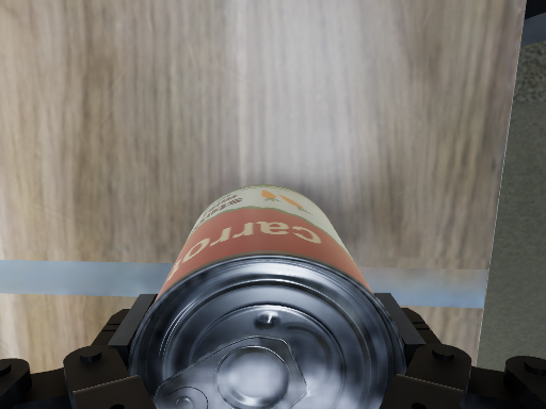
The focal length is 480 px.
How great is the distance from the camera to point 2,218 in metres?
0.205

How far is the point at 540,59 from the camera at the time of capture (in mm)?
1050

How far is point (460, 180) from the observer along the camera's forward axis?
8.15 inches

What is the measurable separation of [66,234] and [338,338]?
144mm

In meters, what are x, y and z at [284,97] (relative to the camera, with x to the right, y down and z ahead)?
(0.004, -0.043, 0.199)

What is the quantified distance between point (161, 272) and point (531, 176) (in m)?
1.088

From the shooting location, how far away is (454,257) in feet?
0.700

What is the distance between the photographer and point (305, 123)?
0.201m

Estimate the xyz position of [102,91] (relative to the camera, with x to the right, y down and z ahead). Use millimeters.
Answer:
(-70, -45, 197)

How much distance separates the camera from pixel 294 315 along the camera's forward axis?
0.364ft

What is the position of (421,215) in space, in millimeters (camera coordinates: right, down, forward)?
(64, 6, 209)

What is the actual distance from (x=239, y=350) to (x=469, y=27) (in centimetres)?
15.8

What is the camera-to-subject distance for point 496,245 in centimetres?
112.4

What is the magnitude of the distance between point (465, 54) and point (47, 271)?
0.199 metres

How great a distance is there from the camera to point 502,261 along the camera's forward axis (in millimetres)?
1132

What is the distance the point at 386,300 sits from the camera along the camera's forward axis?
0.142 m
